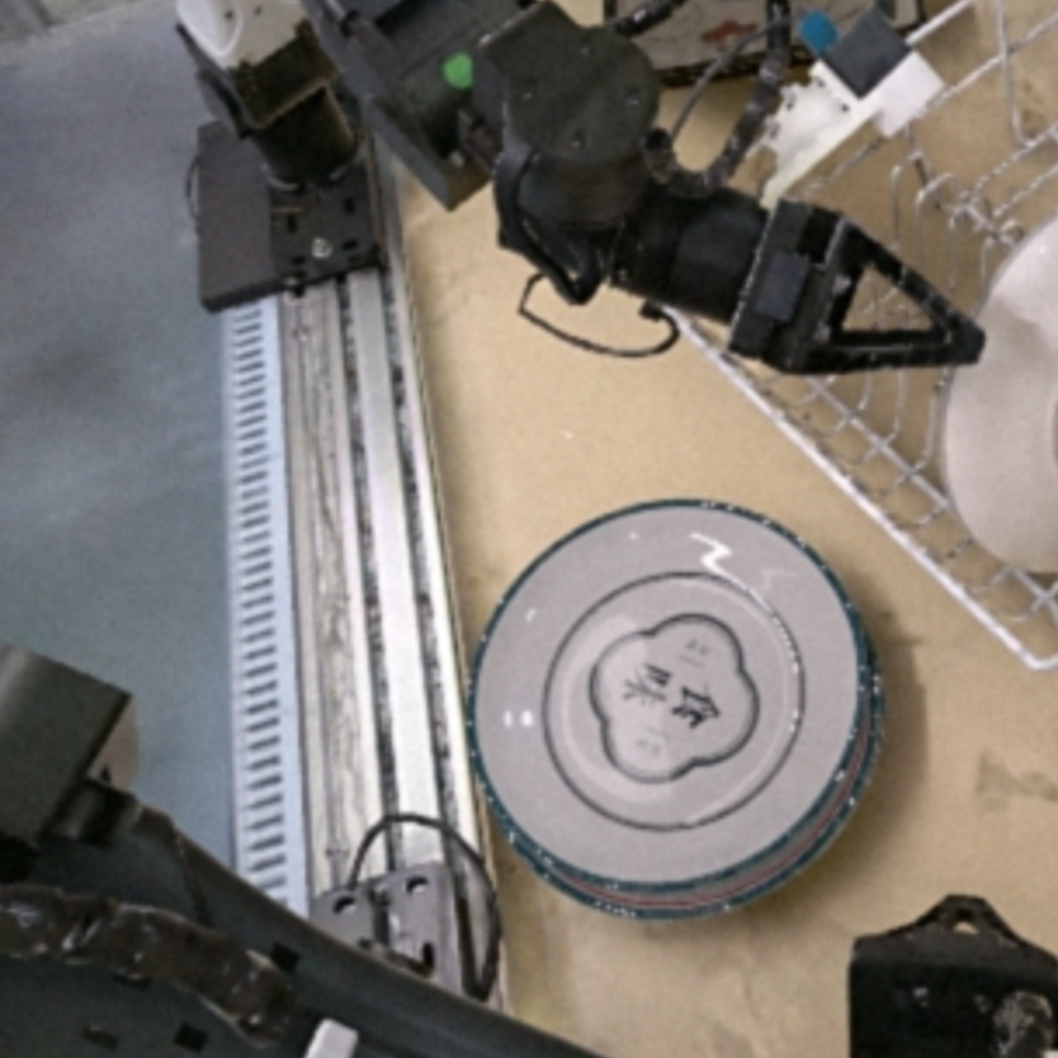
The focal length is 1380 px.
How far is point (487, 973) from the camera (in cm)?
60.9
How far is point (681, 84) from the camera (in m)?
0.946
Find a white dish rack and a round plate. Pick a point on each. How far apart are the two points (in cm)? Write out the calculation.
White dish rack: pixel (692, 331), depth ≈ 70.1 cm
Round plate: pixel (719, 723), depth ≈ 68.0 cm
Difference in the image plane ≈ 19.4 cm
Depth difference = 70.1 - 68.0 = 2.1 cm
Straight-line distance = √(difference in the image plane² + depth difference²) = √(19.4² + 2.1²) = 19.5 cm
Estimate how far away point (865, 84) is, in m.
0.565
